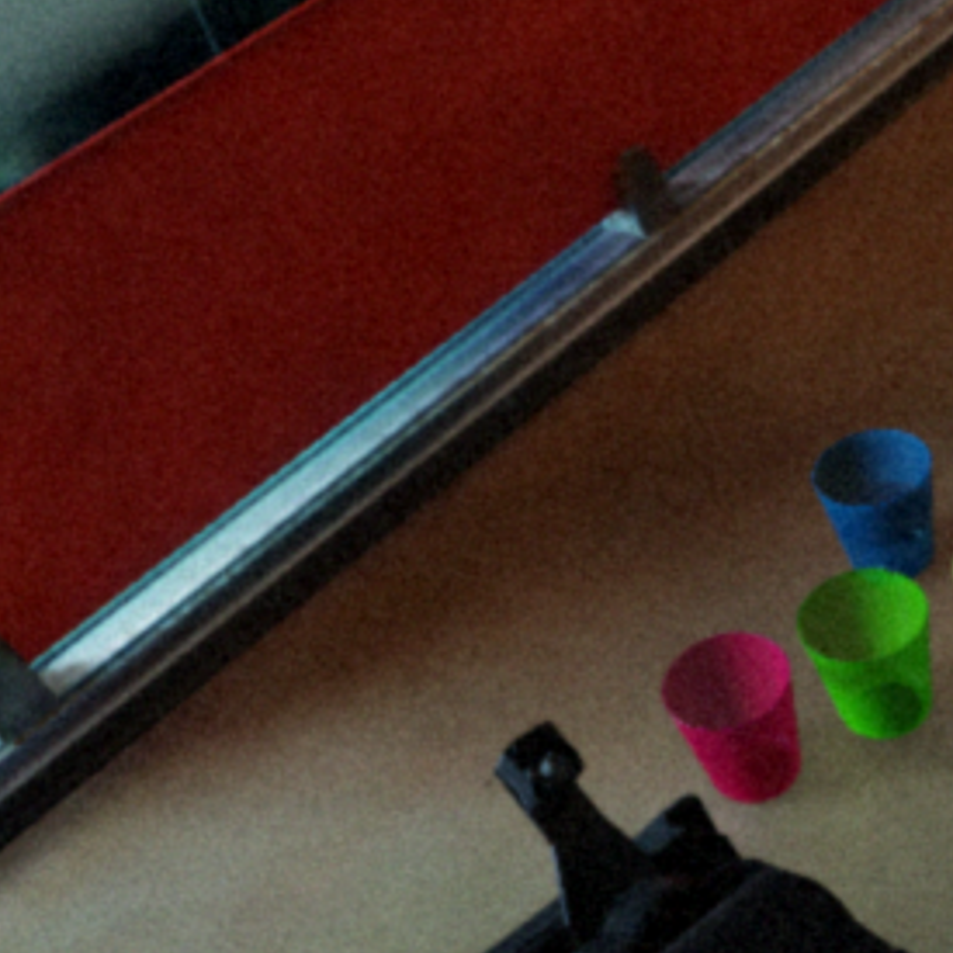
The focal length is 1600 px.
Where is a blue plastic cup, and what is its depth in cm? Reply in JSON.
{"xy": [892, 476], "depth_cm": 108.5}
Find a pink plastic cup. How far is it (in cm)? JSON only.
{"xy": [722, 691], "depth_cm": 99.0}
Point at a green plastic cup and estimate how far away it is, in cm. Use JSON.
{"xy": [878, 680], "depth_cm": 92.6}
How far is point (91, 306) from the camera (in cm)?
114.0
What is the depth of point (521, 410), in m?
1.395
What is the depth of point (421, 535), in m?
1.285
